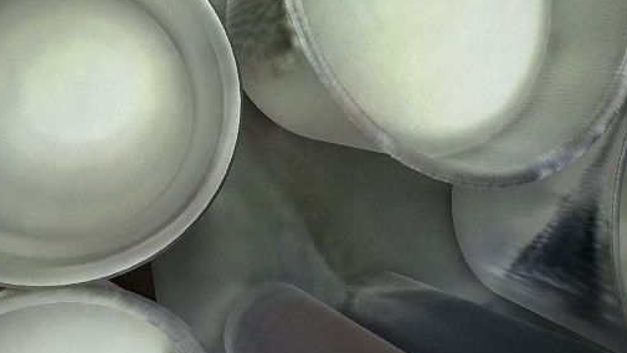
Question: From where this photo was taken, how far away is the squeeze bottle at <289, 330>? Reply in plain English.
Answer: About 240 millimetres.

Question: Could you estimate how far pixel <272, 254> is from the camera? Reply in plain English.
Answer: About 310 millimetres from the camera.

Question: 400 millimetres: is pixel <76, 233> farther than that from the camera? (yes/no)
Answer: no

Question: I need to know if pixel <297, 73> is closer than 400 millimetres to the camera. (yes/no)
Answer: yes

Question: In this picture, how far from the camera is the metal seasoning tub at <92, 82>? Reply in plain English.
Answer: I'd estimate 209 millimetres.

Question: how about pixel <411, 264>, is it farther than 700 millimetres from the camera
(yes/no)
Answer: no

